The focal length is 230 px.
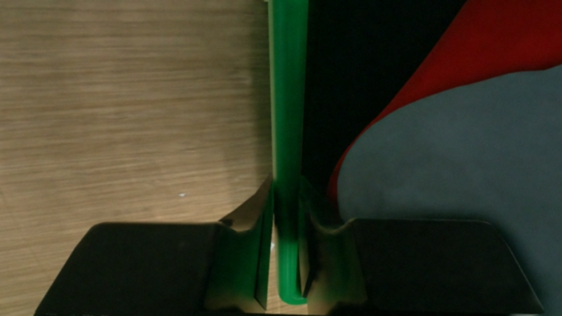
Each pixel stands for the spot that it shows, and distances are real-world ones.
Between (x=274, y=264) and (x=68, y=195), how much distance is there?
0.588 feet

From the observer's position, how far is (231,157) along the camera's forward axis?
0.548 feet

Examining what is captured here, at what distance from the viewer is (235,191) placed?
0.182 metres

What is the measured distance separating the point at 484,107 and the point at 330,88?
0.086 m

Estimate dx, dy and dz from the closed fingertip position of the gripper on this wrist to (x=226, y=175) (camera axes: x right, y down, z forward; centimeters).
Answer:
(-4.5, 0.4, 3.0)

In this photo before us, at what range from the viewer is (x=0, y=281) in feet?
0.576

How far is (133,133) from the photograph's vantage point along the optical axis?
144mm

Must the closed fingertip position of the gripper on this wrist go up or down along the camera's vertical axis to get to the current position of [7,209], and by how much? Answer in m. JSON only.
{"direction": "down", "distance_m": 0.025}

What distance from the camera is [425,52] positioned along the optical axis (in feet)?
0.354

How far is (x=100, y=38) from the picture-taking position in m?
0.118

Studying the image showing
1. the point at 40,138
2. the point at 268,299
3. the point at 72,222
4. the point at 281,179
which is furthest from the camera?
the point at 268,299

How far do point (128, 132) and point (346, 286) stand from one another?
15.2 cm

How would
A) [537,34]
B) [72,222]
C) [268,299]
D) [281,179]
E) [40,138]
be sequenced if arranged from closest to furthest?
[537,34], [281,179], [40,138], [72,222], [268,299]

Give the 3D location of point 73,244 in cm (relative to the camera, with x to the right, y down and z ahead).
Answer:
(-15.6, 6.5, 17.4)

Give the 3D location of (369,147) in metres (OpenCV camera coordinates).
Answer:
(0.026, -0.003, 0.068)

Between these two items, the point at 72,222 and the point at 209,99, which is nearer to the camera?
the point at 209,99

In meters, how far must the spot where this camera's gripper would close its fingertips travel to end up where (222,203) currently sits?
0.072

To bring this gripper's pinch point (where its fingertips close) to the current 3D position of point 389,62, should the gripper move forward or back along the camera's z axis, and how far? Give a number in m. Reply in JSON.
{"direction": "back", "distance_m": 0.031}

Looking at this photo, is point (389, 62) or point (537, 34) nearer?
point (537, 34)

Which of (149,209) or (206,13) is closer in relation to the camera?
(206,13)

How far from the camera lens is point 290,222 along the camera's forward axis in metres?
0.122

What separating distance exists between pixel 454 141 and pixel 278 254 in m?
0.115

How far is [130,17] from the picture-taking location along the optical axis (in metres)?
0.116

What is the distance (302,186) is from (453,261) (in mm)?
90

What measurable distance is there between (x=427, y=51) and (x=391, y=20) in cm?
2.2

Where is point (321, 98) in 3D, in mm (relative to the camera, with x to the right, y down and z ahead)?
(23, -34, 131)

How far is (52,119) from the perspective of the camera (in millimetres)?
131
